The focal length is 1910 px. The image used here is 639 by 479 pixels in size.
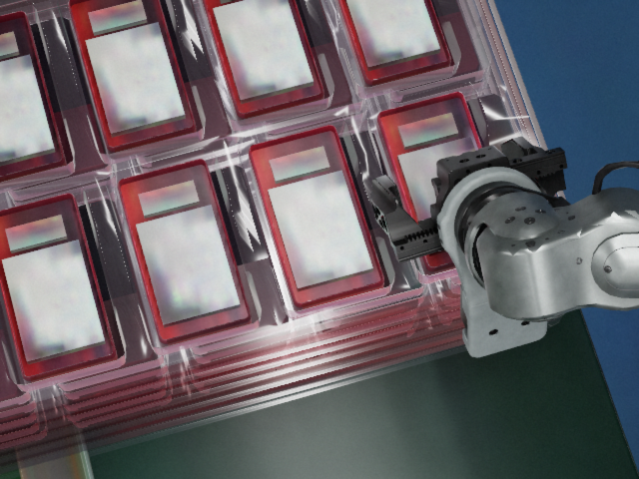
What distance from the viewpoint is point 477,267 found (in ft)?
3.457

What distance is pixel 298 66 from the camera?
4.059ft

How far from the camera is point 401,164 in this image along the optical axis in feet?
3.980

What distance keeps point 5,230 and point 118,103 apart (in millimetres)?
110

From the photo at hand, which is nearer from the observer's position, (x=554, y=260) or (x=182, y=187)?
(x=554, y=260)

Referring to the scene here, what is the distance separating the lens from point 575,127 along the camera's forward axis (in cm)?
218.6

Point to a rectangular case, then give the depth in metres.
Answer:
[324, 231], 1.196 metres

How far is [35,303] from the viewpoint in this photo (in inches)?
46.36

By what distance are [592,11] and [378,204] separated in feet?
3.860

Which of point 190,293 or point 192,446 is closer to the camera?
point 190,293

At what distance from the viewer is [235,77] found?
123.4cm

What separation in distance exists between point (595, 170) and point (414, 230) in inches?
42.91

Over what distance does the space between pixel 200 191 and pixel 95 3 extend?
5.98 inches

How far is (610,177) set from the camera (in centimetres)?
216.4

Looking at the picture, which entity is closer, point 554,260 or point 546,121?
point 554,260

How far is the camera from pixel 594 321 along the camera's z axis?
210.2 centimetres

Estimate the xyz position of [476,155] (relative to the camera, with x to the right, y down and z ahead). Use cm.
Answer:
(9.0, -4.8, 109.5)

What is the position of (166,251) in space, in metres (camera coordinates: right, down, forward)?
(-0.096, 0.008, 1.190)
